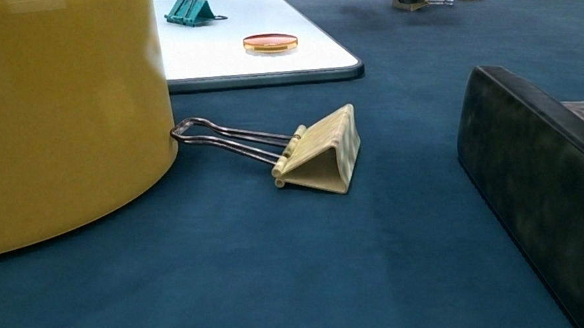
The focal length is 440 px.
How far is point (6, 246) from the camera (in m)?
0.094
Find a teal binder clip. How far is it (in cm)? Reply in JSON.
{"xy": [180, 10], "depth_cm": 30.7}
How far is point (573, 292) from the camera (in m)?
0.076
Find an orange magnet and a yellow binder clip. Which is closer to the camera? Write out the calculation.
Orange magnet: at (281, 45), depth: about 22.5 cm
Yellow binder clip: at (316, 161), depth: about 13.0 cm
Depths: 13.0 < 22.5
Closer to the camera: yellow binder clip
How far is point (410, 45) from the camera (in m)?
0.273
